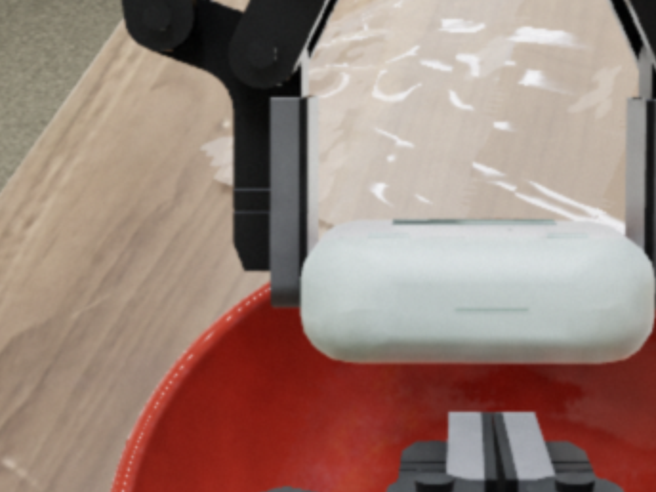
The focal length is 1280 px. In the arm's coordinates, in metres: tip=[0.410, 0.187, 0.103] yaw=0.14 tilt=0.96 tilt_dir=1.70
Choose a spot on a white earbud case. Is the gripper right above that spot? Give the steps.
White earbud case: at (504, 294)
Going straight down, the gripper lands: below the picture
Gap right in the picture ≈ 0.002 m
Gap up in the picture ≈ 0.022 m
Picture right, in the arm's axes = (cos(yaw), sin(yaw)) = (cos(0.14), sin(0.14)) = (0.990, 0.140)
Picture up, in the arm's axes = (-sin(yaw), cos(yaw)) = (-0.140, 0.990)
Move = gap right × picture right + gap up × picture up = 0.002 × (0.990, 0.140) + 0.022 × (-0.140, 0.990) = (-0.001, 0.022) m
New position = tip + move = (0.410, 0.187) + (-0.001, 0.022) = (0.409, 0.209) m
Distance to move = √((-0.001)² + 0.022²) = 0.022 m
Lined up (within 0.02 m)? 0.022 ≥ 0.02, so no
